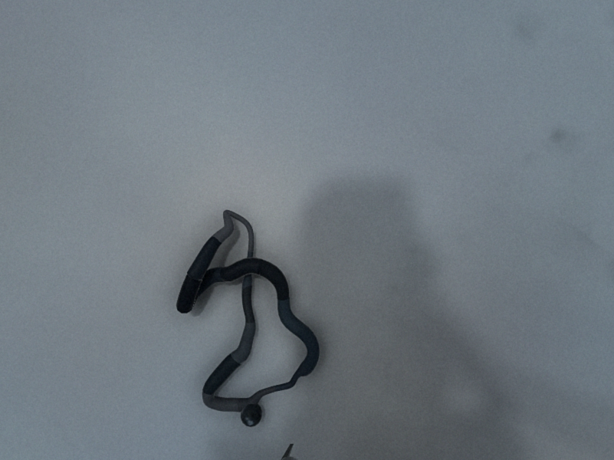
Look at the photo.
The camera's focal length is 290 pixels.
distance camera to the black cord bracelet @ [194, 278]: 97 millimeters
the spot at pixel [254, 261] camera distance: 103 millimeters
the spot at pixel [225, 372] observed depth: 102 millimeters
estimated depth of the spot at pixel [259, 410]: 102 millimeters
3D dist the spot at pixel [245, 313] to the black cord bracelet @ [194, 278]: 24 millimeters
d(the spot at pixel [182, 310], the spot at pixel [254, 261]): 31 millimeters
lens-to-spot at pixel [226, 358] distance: 104 millimeters
